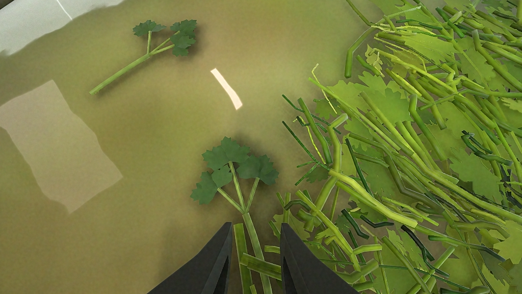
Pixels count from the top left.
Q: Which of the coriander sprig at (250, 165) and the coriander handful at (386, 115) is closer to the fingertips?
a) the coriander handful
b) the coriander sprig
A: b
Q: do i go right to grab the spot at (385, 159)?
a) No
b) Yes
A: b
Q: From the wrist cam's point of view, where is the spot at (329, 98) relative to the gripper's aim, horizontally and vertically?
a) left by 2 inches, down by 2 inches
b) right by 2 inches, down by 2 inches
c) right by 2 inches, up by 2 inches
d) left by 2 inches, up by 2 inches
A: c
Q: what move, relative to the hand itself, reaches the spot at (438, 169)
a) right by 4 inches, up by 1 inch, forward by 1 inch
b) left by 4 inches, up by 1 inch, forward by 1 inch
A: a
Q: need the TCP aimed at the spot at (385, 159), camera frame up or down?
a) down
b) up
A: b
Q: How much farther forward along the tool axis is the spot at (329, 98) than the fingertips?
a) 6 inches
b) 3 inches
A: b
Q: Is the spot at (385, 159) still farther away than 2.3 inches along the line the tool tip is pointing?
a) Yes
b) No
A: b
